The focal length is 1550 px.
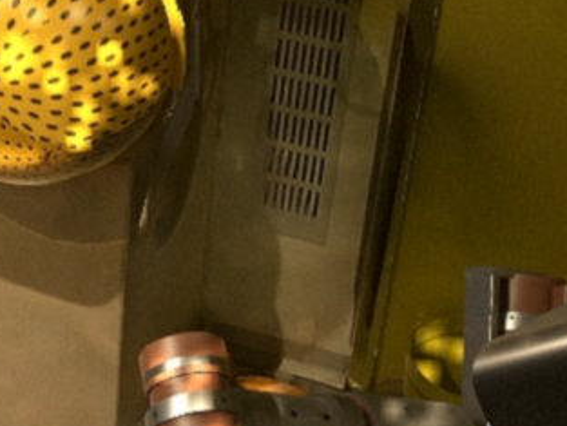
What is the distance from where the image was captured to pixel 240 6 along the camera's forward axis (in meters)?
1.347

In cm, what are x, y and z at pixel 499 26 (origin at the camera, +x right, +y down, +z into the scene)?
(17.9, -15.5, 129.8)

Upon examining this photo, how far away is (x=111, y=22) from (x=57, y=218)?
23.3 centimetres

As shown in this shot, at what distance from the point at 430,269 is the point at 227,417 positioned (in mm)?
513

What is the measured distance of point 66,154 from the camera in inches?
41.97

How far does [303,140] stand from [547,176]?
217mm

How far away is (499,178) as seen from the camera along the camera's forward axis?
137.1 cm

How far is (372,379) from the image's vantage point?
1.521 meters

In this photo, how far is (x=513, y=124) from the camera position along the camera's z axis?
4.398 feet

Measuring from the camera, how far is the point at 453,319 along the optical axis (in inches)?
56.63

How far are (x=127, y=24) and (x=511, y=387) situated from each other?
62.2cm

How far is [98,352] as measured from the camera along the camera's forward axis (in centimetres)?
127.2

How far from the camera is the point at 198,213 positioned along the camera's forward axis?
1.432 metres

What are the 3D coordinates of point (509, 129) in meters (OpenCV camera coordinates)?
(0.194, -0.072, 1.344)

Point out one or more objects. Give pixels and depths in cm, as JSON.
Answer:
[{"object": "large yellow colander", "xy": [13, 86], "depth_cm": 103.3}]
